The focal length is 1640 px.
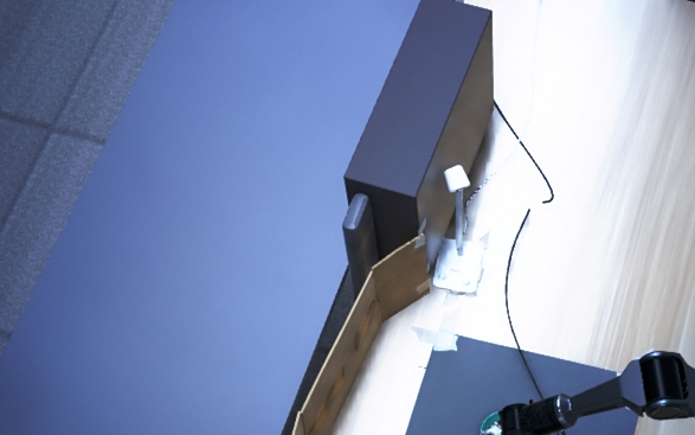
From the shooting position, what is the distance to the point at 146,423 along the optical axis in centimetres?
305.4

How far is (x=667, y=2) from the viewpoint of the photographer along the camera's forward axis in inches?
135.34

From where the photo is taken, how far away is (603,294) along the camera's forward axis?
10.204 ft

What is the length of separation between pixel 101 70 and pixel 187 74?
3.315 ft

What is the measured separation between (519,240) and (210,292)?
60.7 centimetres

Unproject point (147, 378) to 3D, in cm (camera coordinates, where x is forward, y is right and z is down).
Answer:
(310.0, -37.6, 30.3)

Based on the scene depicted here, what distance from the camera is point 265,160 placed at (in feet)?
10.899

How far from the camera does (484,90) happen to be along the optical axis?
3.189 metres

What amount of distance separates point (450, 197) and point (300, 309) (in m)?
0.360

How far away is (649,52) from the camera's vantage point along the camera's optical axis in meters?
3.378

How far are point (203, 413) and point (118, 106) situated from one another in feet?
4.843

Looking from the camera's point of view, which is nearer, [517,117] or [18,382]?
[18,382]

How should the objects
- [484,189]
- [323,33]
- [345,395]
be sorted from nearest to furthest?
[345,395] → [484,189] → [323,33]

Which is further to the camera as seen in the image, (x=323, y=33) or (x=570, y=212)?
(x=323, y=33)

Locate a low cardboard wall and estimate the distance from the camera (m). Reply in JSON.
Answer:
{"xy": [400, 269], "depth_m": 2.995}

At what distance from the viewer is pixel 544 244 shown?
3.174 m

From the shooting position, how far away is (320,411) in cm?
290.1

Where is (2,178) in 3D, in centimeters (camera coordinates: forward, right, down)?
(425.1, -88.7, -10.1)
